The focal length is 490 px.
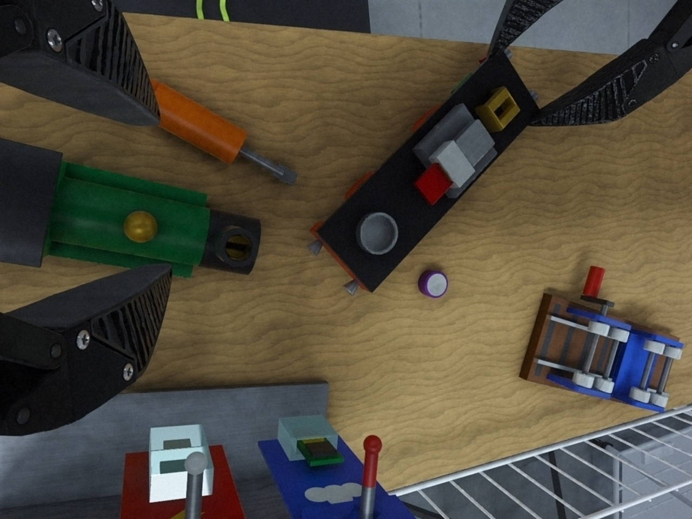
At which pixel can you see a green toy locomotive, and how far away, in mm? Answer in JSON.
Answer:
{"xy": [39, 202], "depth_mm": 197}

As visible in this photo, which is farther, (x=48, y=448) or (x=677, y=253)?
(x=677, y=253)

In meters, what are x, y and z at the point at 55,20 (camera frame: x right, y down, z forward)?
(-0.068, -0.056, 0.116)

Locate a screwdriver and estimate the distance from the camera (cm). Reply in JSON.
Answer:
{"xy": [191, 127], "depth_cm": 25.0}

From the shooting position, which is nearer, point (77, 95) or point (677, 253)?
point (77, 95)

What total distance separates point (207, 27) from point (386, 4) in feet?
3.853

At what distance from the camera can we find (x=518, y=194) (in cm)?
35.4

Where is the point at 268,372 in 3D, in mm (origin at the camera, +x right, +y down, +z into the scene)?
(-47, 68, 299)

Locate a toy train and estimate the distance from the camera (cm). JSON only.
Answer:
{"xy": [388, 232], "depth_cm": 27.6}

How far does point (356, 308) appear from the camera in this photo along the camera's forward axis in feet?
1.037

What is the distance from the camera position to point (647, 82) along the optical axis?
0.917 feet

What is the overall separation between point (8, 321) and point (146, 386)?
0.186m

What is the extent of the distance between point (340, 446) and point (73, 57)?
206 mm

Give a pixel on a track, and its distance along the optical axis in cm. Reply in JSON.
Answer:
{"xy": [570, 358], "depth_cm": 37.7}

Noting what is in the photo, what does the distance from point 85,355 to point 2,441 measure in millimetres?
170

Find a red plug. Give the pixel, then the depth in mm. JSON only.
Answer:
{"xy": [430, 189], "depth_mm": 268}

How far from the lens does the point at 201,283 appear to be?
0.278m

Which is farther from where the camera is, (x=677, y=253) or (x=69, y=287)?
(x=677, y=253)

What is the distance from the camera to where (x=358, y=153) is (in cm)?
30.5

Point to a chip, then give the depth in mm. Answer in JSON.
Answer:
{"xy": [320, 455], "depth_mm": 223}

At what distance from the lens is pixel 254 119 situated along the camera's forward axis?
0.279 metres

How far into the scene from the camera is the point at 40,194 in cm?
19.7

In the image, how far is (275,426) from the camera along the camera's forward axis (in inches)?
11.67
